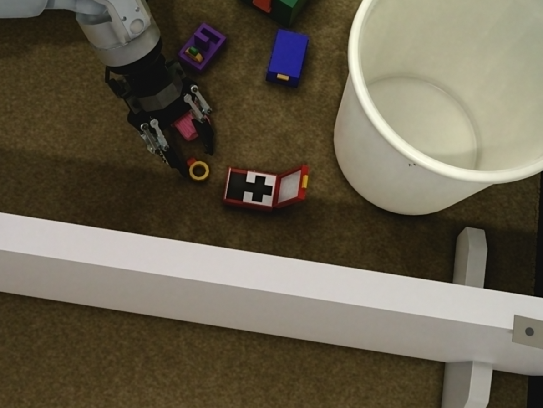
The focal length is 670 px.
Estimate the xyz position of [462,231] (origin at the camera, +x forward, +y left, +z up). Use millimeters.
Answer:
(894, -254, -37)

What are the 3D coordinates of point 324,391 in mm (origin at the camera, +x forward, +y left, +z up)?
(848, -67, -237)

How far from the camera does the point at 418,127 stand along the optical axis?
37.26 inches

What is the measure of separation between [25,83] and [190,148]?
24.4 centimetres

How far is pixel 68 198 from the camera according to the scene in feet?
2.899

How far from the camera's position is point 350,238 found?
2.961 ft

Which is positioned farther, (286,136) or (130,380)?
(286,136)

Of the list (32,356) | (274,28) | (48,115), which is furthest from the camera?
(274,28)

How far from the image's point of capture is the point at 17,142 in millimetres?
897

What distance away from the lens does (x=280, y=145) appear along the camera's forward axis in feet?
3.045

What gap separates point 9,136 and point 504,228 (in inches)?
26.92

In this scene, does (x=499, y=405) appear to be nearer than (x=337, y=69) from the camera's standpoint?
Yes

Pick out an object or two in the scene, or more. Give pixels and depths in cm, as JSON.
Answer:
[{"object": "ring holder", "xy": [207, 38], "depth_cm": 91.1}, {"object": "blue case", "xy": [288, 59], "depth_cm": 92.7}, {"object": "ruby ring", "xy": [193, 161], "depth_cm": 90.2}, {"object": "red case", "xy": [247, 195], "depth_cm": 88.1}, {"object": "white partition", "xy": [12, 248], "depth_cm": 45.8}]

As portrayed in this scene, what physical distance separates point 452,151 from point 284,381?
0.391 meters

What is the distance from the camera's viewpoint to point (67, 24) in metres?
0.947

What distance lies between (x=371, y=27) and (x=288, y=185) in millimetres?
223

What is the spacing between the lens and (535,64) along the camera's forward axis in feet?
2.612

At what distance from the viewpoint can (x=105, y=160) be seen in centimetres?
90.1
